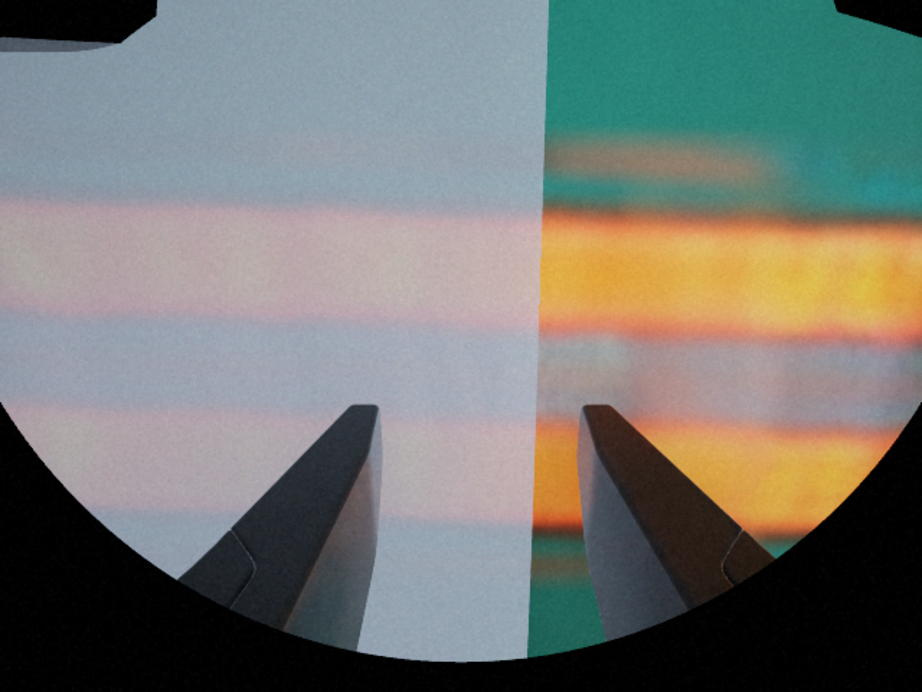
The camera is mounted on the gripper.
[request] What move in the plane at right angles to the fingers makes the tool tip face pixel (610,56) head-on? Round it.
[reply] Move 2 cm right and 5 cm up.
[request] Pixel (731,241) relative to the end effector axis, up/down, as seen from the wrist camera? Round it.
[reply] I'd say 2 cm up.
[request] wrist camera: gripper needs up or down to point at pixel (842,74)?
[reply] Up, in the camera frame.
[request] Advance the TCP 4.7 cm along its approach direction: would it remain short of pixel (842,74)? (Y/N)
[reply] N.
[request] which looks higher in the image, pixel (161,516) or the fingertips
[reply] The fingertips are higher in the image.
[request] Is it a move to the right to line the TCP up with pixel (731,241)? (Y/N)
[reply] Y.
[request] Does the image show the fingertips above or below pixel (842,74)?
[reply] The fingertips appear below pixel (842,74) in the image.
